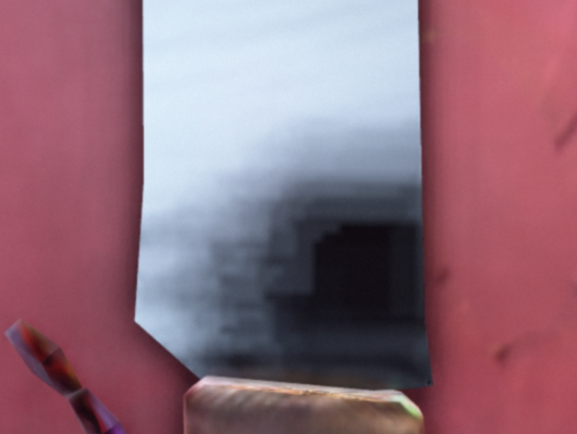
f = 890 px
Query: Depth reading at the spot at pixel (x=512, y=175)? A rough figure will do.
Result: About 10 centimeters from the camera.
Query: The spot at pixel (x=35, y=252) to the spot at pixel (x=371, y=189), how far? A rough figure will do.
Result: Around 4 centimeters, point to point.
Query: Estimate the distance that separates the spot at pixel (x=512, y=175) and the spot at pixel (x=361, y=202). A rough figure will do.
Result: roughly 2 centimeters
